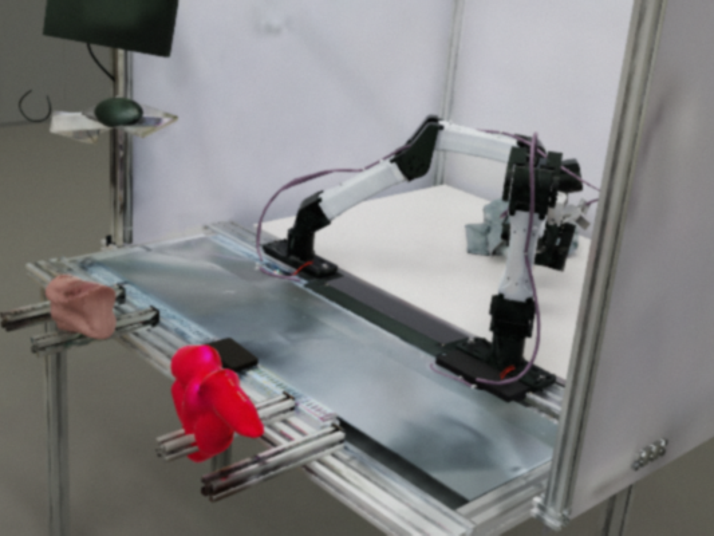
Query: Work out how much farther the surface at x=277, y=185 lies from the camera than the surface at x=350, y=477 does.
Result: 1.10 meters
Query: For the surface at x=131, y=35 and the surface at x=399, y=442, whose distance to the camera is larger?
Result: The surface at x=131, y=35
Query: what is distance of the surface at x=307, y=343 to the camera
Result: 1.95 meters
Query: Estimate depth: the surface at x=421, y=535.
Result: 1.43 meters
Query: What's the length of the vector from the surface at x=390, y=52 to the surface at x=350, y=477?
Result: 1.52 meters
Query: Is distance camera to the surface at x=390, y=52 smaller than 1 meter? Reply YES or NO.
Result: NO
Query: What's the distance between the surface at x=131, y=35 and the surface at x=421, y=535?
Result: 1.18 meters
